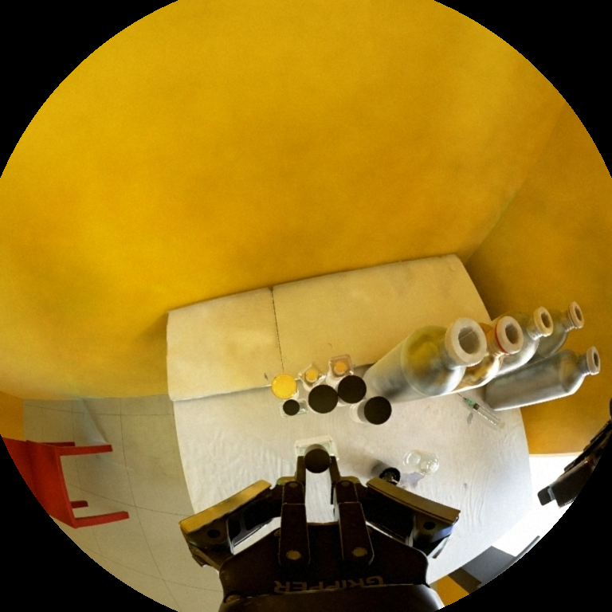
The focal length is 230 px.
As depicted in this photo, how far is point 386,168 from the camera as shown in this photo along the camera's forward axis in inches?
8.66

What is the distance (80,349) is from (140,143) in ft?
1.956

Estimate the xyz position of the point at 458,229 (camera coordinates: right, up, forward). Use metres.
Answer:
(0.289, 0.146, 0.349)

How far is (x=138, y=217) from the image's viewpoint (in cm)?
19.3

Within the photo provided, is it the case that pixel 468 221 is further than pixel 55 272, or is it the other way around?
pixel 468 221

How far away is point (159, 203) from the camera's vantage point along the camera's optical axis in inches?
7.48

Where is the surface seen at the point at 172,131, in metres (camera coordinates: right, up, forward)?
(-0.114, 0.149, 0.131)

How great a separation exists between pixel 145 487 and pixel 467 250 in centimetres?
177.8

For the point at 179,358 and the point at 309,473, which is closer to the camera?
the point at 309,473

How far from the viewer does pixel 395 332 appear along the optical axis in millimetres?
347

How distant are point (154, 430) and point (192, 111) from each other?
4.639 feet

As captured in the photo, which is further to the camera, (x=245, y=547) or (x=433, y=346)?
(x=245, y=547)

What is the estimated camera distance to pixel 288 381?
241 millimetres

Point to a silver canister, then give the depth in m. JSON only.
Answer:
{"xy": [499, 390], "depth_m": 0.264}

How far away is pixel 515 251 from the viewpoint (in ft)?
1.036

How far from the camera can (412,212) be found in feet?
0.963

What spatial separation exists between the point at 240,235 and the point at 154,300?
0.661ft

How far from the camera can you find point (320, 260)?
354 millimetres
